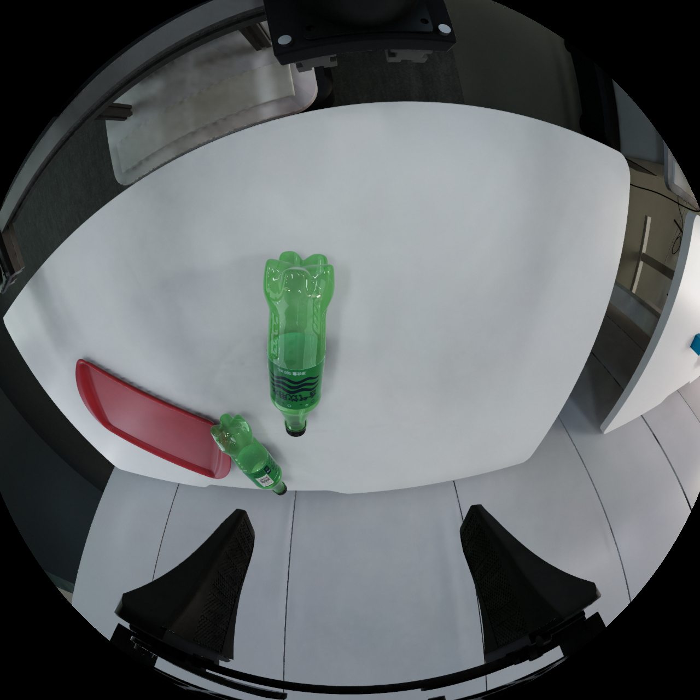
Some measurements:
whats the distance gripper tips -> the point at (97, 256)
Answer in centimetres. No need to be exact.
42 centimetres
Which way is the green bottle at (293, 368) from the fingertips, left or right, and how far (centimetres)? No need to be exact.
6 centimetres left
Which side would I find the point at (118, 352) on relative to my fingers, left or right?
left
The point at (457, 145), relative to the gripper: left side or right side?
right
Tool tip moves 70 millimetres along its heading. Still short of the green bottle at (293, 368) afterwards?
yes
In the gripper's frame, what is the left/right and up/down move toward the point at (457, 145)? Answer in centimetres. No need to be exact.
9 centimetres right / 24 centimetres up
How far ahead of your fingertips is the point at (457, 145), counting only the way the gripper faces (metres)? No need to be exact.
0.14 metres
